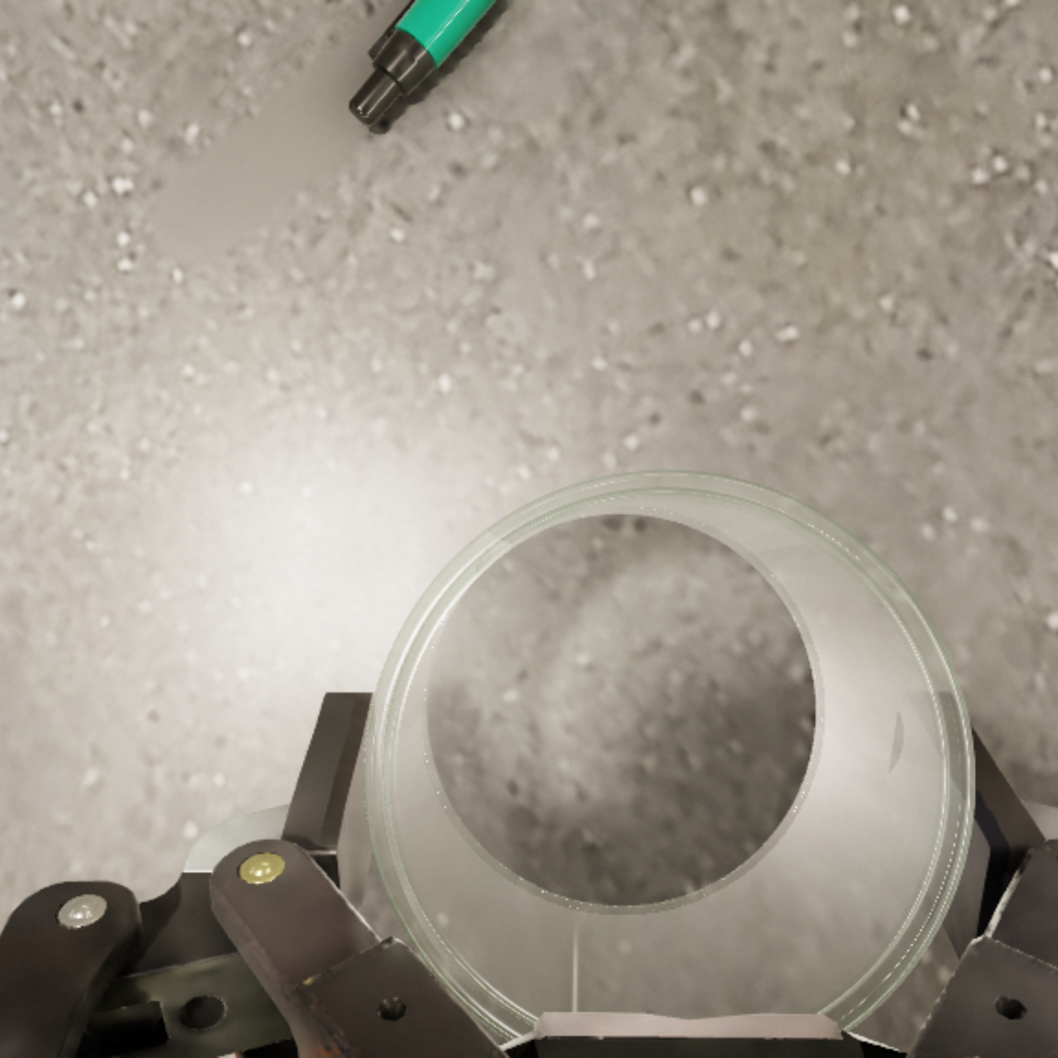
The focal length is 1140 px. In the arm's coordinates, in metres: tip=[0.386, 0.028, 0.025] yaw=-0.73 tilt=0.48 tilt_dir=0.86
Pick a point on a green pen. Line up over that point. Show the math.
Green pen: pixel (393, 78)
Where the gripper would land: (614, 687)
Error right in the image ≈ -0.044 m
Error up in the image ≈ 0.121 m
Image right, in the arm's axes = (cos(yaw), sin(yaw)) = (cos(-0.73), sin(-0.73)) = (0.745, -0.667)
Image up, in the arm's axes = (-sin(yaw), cos(yaw)) = (0.667, 0.745)
Move = error right × image right + error up × image up = -0.044 × (0.745, -0.667) + 0.121 × (0.667, 0.745) = (0.048, 0.119) m
New position = tip + move = (0.386, 0.028) + (0.048, 0.119) = (0.434, 0.147) m
Length of the move = √(0.048² + 0.119²) = 0.128 m
Already lined up (within 0.02 m)? 0.128 ≥ 0.02, so no
